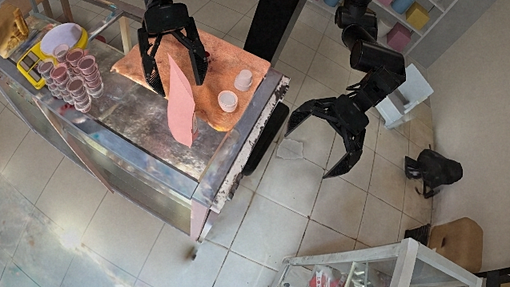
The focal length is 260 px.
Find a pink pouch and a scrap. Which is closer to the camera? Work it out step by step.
Pink pouch: pixel (183, 103), depth ≈ 43.2 cm
Scrap: pixel (286, 151), depth ≈ 179.2 cm
Compare the depths: 43.2 < 179.2
Closer: pink pouch
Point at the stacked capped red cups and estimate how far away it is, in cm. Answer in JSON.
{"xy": [81, 89], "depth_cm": 46.3}
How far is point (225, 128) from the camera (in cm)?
61.5
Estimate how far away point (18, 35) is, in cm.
49.5
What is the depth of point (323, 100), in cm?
50.1
